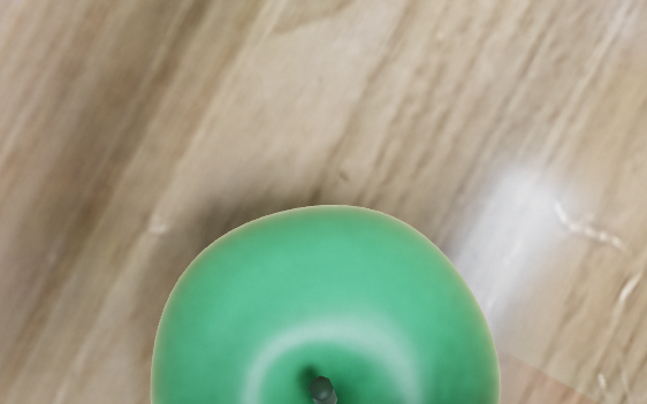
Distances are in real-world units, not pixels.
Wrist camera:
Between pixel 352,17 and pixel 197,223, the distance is 6.6 centimeters.
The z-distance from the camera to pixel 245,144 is 19.5 centimeters.
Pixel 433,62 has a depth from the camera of 19.6 centimeters.
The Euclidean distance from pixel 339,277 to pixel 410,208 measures 6.8 centimeters.
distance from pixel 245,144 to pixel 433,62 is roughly 5.2 centimeters
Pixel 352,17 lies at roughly 19.5 centimeters from the camera.
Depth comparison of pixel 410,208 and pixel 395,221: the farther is pixel 410,208.
